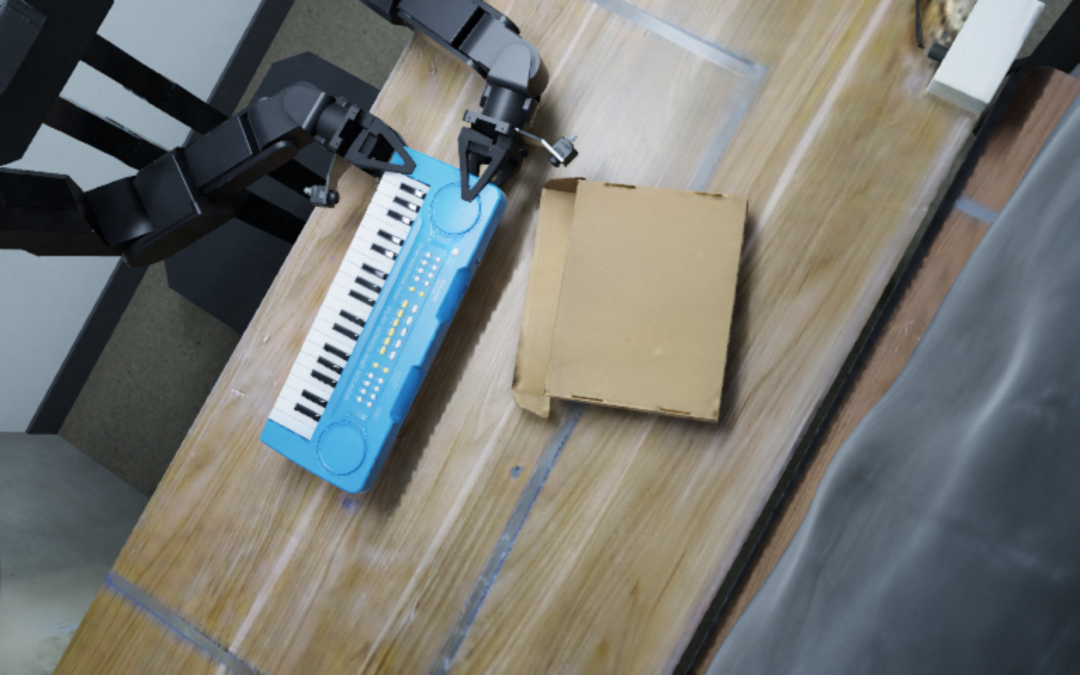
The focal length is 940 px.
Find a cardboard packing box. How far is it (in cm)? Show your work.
Location: (640, 346)
Edge pixels: (614, 407), (645, 185)
Size in the image = √((645 − 614)² + (407 − 185)²) = 224 px
Physical size ≈ 28.1 cm
Depth = focal length × physical size / size in the image = 940 × 28.1 / 224 = 117.9 cm
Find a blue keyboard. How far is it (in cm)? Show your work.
Location: (421, 236)
Edge pixels: (311, 472), (456, 167)
Size in the image = √((456 − 311)² + (472 − 167)²) = 338 px
Physical size ≈ 42.6 cm
Depth = focal length × physical size / size in the image = 940 × 42.6 / 338 = 118.5 cm
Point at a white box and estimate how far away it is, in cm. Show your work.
Location: (996, 33)
Edge pixels: (959, 32), (1012, 63)
Size in the image = √((1012 − 959)² + (63 − 32)²) = 61 px
Physical size ≈ 7.2 cm
Depth = focal length × physical size / size in the image = 940 × 7.2 / 61 = 111.0 cm
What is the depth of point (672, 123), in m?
1.246
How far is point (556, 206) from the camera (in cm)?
125.5
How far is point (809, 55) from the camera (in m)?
1.220
